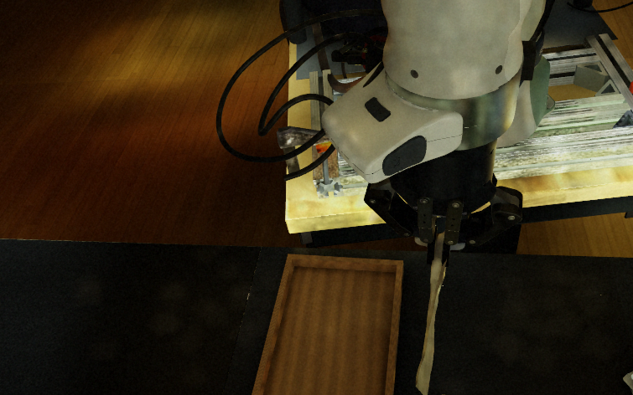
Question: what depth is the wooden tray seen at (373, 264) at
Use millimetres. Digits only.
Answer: 751

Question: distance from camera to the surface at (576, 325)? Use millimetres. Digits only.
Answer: 678

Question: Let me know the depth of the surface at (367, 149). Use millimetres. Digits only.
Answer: 345

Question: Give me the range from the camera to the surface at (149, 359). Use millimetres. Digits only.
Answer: 726

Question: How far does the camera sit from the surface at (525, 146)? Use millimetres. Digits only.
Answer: 785

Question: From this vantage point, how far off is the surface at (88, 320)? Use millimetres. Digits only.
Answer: 781

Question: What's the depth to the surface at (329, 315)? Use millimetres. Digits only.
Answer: 724

